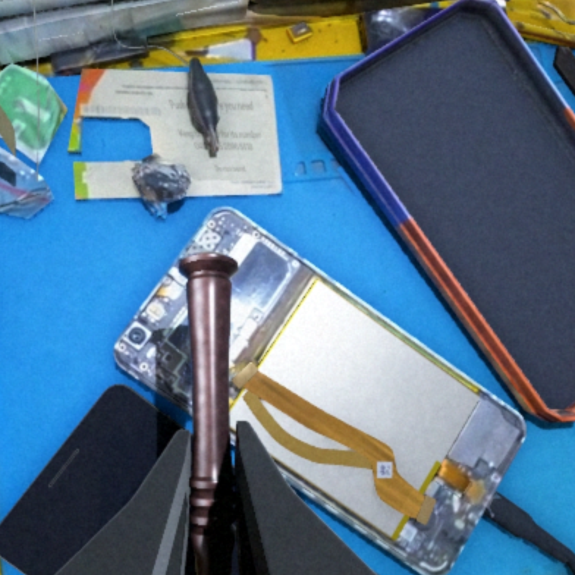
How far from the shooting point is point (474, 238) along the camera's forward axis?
0.678 feet

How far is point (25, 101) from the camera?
16.9cm

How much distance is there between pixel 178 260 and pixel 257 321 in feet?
0.131

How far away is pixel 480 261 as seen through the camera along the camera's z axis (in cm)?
20.6

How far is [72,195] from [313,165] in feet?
0.335

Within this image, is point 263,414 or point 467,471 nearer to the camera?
point 263,414

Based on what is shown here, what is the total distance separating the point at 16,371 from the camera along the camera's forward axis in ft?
0.496

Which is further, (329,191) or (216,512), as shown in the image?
(329,191)

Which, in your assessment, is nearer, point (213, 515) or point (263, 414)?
point (213, 515)

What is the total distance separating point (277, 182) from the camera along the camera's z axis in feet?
0.623

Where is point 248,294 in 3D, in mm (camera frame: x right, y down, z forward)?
(-17, 4, 174)

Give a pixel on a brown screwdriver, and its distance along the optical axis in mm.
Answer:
[210,351], 108 mm

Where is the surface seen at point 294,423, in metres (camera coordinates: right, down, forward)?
(0.002, 0.054, 0.169)

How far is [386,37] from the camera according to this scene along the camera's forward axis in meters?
0.214

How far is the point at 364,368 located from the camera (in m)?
0.180

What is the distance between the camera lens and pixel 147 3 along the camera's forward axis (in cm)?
17.1

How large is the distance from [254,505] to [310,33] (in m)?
0.204

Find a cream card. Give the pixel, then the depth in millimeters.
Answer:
(254, 165), 189 millimeters

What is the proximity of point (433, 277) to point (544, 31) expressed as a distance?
13.2cm
